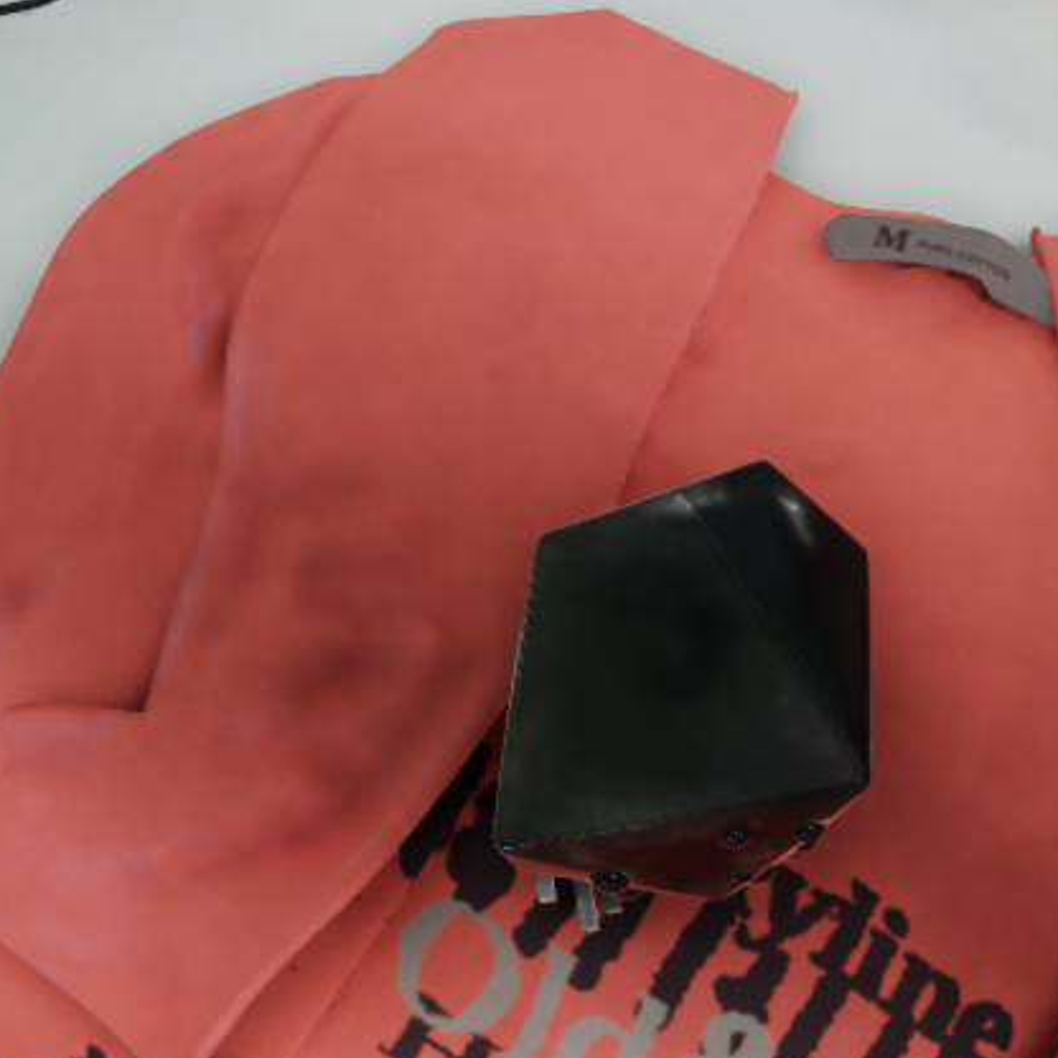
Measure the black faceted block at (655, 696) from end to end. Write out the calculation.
Physical span ≈ 5.8 cm
Edges: (511, 696), (872, 696)
Apparent span = 872 - 511 = 361 px
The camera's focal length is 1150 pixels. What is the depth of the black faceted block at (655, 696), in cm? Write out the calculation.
Distance from the camera = focal length × physical span / apparent span = 1150 × 5.8 / 361 = 18.5 cm
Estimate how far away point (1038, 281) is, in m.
0.268
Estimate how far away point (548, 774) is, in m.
0.176
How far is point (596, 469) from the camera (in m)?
0.241
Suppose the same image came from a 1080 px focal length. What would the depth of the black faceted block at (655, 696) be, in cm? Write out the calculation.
Distance from the camera = focal length × physical span / apparent span = 1080 × 5.8 / 361 = 17.4 cm
